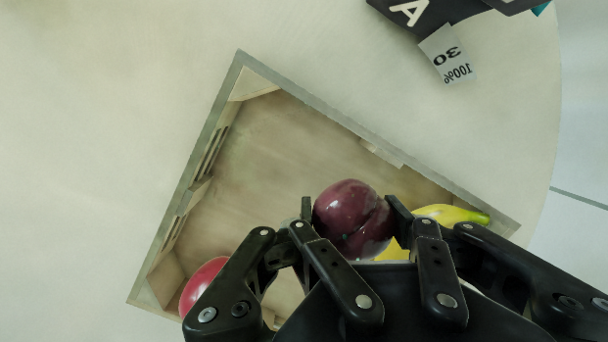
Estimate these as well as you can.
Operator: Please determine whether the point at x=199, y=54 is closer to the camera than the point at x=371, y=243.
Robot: No.
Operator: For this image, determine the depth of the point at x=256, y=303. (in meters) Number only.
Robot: 0.074
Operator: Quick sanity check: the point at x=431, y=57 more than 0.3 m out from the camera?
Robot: No.
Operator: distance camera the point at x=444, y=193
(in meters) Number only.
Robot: 0.255
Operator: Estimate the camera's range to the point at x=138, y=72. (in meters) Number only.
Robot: 0.218
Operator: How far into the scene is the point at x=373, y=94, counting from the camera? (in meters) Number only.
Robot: 0.227
